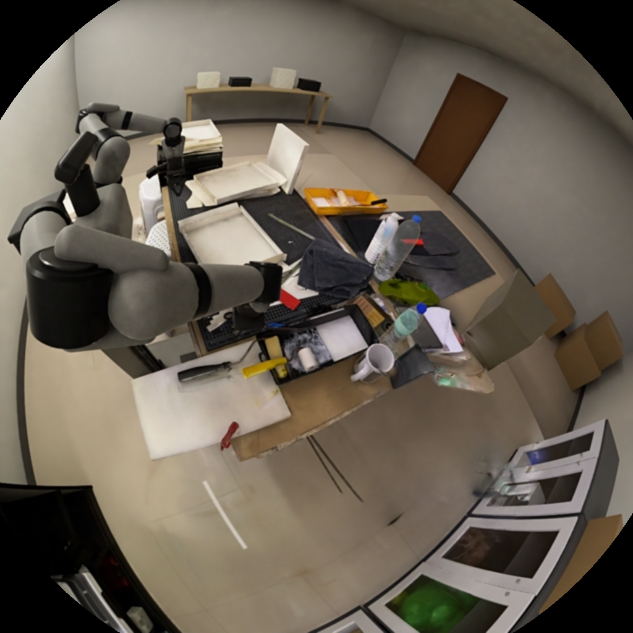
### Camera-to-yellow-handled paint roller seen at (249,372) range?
0.570 m or so.

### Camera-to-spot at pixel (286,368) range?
0.656 m or so.

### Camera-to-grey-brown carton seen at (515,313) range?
0.704 m or so.

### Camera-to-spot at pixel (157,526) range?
0.839 m or so.

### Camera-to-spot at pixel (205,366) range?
0.595 m or so.

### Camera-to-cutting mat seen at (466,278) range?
1.118 m or so.

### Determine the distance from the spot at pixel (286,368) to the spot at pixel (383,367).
Around 0.276 m.

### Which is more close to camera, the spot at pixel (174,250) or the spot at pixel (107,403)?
That's the spot at pixel (174,250).

